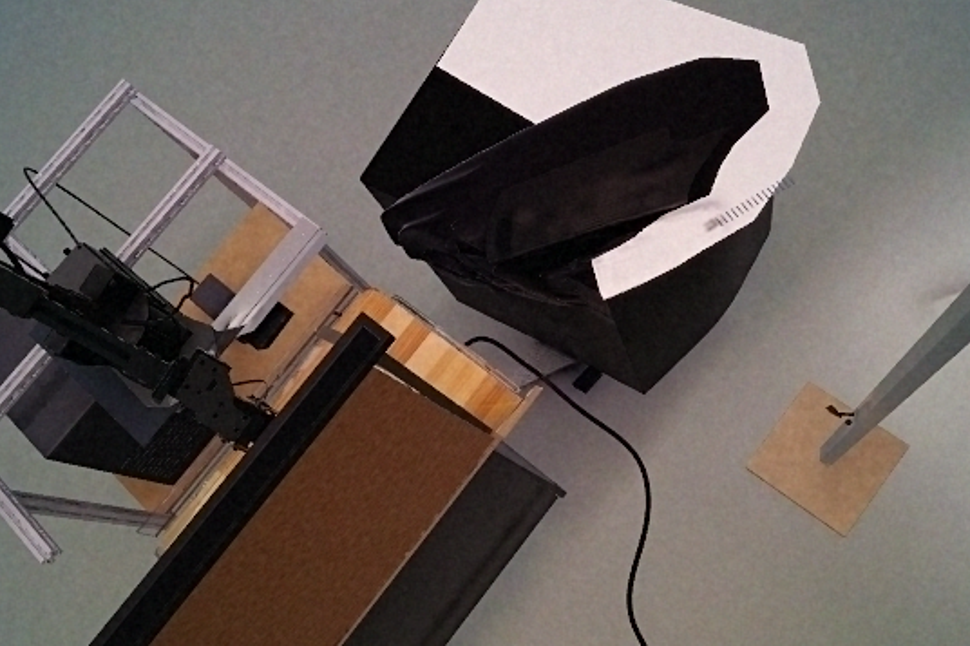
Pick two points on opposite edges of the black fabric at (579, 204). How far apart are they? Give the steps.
Actual span ≈ 49.6 cm
Edge pixels: (445, 276), (769, 104)
Span in pixels = sqrt((769 - 445)^2 + (276 - 104)^2) = 367 px
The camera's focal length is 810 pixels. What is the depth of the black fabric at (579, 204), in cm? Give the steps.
Distance from the camera = focal length * actual span / span in pixels = 810 * 49.6 / 367 = 109.5 cm
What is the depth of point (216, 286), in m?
1.46
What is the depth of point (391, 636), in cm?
103.6
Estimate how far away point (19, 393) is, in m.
1.08
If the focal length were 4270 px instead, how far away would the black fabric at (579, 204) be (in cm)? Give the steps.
Distance from the camera = focal length * actual span / span in pixels = 4270 * 49.6 / 367 = 577.1 cm
